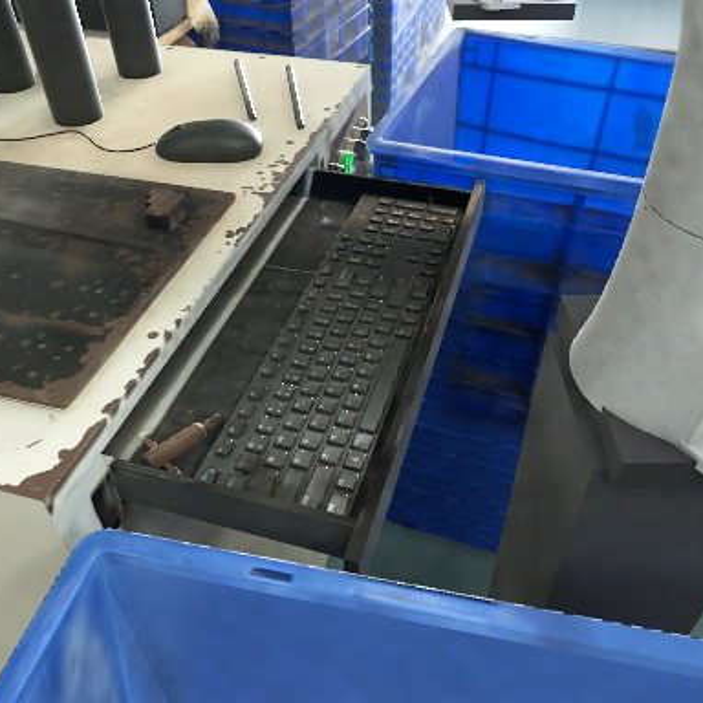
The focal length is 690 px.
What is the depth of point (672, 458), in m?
0.430
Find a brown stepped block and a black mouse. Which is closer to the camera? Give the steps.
Brown stepped block: at (169, 215), depth ≈ 64.9 cm
Black mouse: at (211, 136), depth ≈ 75.8 cm
Depths: 64.9 < 75.8
Answer: brown stepped block
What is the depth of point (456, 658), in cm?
42.4
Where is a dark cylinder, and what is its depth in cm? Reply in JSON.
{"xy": [10, 68], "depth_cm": 90.3}
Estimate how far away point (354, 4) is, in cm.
180.0
